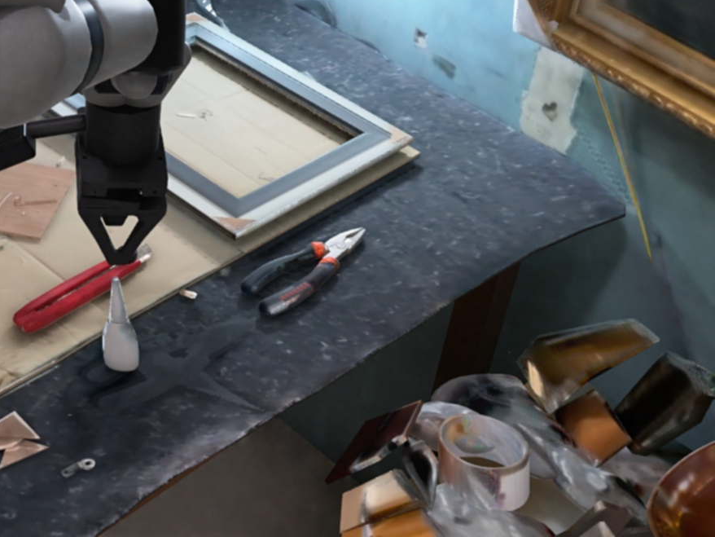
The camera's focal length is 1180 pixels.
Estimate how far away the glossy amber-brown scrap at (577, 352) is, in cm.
125.9
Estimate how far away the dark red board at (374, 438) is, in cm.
112.0
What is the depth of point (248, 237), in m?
1.24
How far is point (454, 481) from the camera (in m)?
1.07
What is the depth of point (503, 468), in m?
1.06
